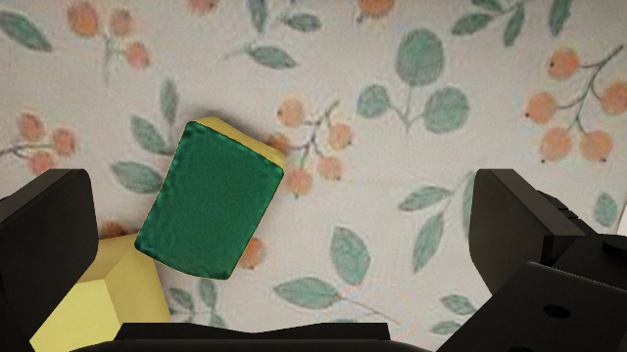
The lateral and vertical move bringing the gripper in line with point (201, 67) is 6.4 cm left and 0.1 cm up.
The axial distance from the jaws to point (507, 104) is 21.8 cm.
The TCP must translate sideways to align with point (504, 137), by 12.9 cm right.
Measured sideways from the fingers, the position of point (507, 104) is 12.9 cm right.
